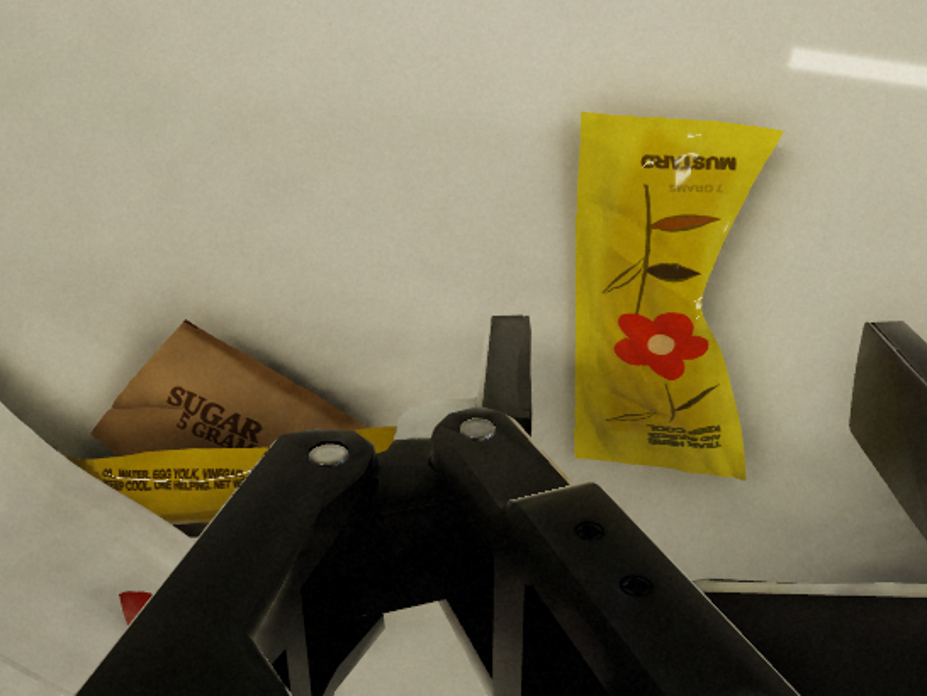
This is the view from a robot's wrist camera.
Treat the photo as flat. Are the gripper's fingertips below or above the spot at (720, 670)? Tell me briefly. In the photo, the gripper's fingertips are above the spot at (720, 670).
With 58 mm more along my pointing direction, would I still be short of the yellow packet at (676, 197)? No.
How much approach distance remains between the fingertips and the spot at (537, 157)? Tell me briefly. 31 mm forward.
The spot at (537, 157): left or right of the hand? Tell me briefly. From what I can see, left.
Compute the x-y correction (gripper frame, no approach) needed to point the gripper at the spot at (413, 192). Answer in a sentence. It's 52 mm left and 21 mm up in the gripper's frame.
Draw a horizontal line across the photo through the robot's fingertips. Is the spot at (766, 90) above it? Yes.
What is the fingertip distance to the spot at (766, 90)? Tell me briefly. Roughly 55 mm.
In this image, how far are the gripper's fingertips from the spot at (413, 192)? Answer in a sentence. It measures 64 mm.
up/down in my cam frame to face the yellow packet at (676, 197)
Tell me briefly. Direction: up.
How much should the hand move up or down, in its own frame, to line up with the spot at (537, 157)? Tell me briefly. A correction of 28 mm up.
